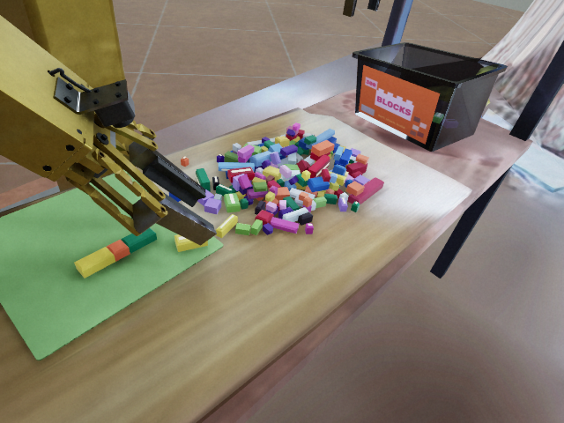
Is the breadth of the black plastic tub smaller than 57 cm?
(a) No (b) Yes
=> b
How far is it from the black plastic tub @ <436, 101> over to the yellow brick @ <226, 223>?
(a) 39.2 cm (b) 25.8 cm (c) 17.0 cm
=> a
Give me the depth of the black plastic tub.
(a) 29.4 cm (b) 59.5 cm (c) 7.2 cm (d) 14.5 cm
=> b
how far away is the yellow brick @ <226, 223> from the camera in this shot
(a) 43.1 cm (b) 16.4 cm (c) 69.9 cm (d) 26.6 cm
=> a
